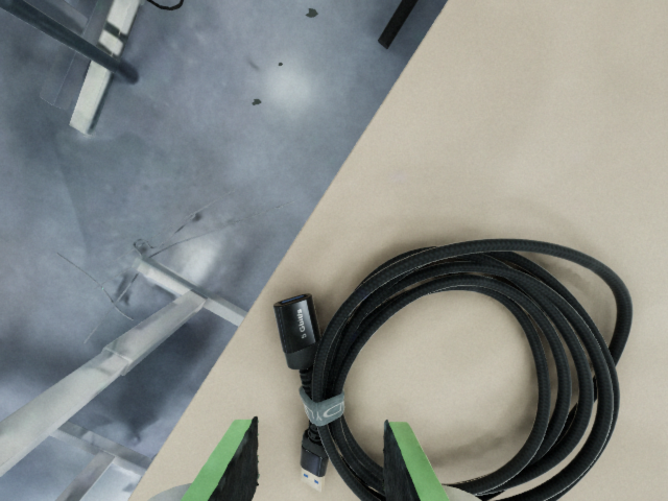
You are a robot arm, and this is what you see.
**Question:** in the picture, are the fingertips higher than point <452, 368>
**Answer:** no

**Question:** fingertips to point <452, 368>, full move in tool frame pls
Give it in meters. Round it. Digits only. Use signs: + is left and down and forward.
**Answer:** (-0.06, -0.02, 0.03)

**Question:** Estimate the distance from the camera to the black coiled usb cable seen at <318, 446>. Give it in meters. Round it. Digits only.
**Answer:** 0.12

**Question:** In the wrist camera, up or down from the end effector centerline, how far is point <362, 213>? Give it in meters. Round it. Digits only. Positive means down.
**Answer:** -0.09

